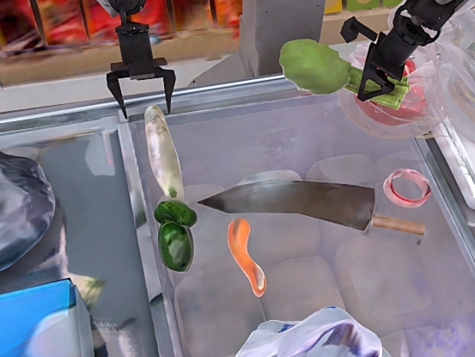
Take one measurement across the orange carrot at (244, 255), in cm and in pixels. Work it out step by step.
Real size ≈ 16.7 cm
Endpoints: (234, 219), (257, 296)
Apparent size = √((257 − 234)² + (296 − 219)²) = 80 px
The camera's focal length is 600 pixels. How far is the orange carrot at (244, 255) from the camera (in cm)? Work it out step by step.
Depth = focal length × real size / apparent size = 600 × 16.7 / 80 = 125.2 cm
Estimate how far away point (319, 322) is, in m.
1.009
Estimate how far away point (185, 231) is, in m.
1.160
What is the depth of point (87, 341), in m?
1.044
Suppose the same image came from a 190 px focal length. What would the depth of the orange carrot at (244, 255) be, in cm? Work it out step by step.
Depth = focal length × real size / apparent size = 190 × 16.7 / 80 = 39.7 cm
